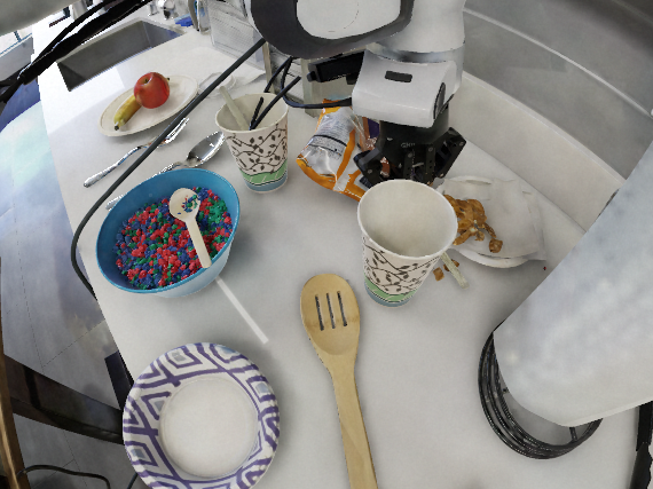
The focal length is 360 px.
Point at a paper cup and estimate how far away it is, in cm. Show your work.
Pixel: (412, 215)
Opposite edges: (403, 179), (414, 292)
Size in pixels = √((414 − 403)² + (292 − 179)²) = 114 px
Actual size ≈ 10.7 cm
Distance from the camera = focal length × actual size / size in pixels = 360 × 10.7 / 114 = 33.8 cm
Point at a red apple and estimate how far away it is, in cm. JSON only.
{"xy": [144, 94], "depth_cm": 56.1}
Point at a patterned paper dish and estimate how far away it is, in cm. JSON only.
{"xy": [226, 442], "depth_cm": 31.2}
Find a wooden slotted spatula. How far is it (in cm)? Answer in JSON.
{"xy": [329, 341], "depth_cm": 35.0}
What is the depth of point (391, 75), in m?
0.23
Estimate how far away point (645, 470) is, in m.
0.22
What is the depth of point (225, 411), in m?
0.33
